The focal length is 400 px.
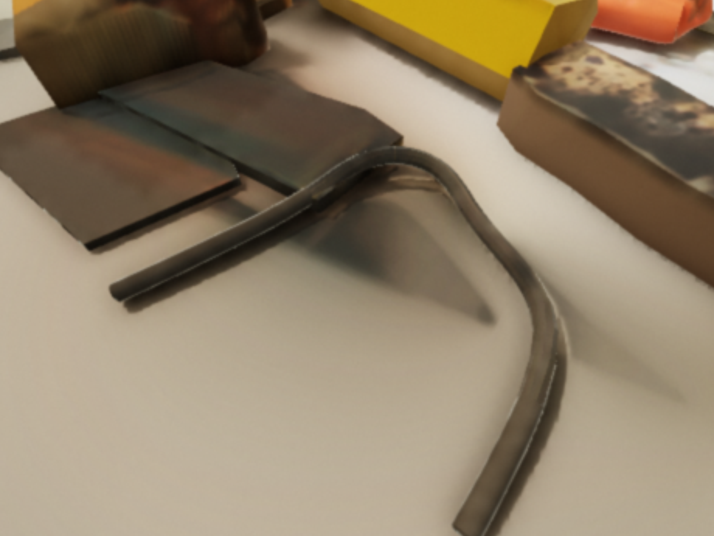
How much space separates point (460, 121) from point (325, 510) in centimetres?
17.3

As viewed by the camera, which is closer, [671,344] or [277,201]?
[671,344]

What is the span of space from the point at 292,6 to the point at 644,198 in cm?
25.4

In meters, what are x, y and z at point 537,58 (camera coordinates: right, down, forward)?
(0.077, -0.090, 0.173)

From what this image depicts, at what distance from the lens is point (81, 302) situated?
5.56 inches

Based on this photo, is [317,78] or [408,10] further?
[317,78]

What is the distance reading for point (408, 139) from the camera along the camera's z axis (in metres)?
0.190

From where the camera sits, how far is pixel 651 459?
0.359 ft

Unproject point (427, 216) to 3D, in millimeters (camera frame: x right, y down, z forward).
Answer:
(28, -21, 161)

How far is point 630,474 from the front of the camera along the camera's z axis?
0.108m

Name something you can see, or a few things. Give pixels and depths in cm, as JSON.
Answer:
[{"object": "dark grey board", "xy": [266, 131], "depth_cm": 18.3}, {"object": "brown block", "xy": [694, 198], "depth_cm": 12.8}, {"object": "dark flat board", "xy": [138, 163], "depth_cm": 17.6}, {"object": "dark grey cord", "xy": [528, 396], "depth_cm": 11.2}]

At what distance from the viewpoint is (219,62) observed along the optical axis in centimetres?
22.6

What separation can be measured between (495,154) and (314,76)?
11.1cm

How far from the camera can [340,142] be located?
17.7 centimetres

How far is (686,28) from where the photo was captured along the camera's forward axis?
0.221 metres

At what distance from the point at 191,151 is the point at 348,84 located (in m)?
0.092

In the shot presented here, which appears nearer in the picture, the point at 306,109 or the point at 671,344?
the point at 671,344

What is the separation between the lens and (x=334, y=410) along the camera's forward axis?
118mm
